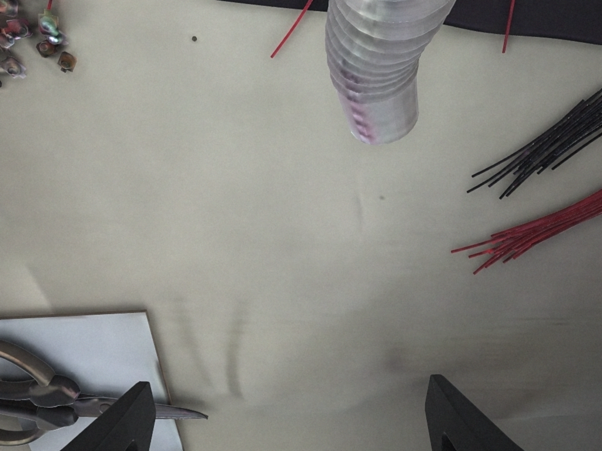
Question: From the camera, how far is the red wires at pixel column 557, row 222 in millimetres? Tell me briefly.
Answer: 219 millimeters.

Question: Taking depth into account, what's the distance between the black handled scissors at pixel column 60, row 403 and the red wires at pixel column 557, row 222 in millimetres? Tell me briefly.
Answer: I get 283 millimeters.

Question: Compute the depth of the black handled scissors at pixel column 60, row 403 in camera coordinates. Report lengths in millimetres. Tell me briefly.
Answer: Roughly 248 millimeters from the viewpoint.

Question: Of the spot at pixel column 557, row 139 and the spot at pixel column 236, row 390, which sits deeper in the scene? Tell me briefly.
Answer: The spot at pixel column 236, row 390, I'd say.

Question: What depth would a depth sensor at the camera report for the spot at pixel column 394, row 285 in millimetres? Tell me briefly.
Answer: It's 237 millimeters away.

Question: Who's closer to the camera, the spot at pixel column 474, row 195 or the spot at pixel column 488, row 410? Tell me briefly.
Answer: Looks like the spot at pixel column 474, row 195.

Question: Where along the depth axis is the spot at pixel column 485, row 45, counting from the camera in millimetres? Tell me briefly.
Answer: It's about 192 millimeters away.

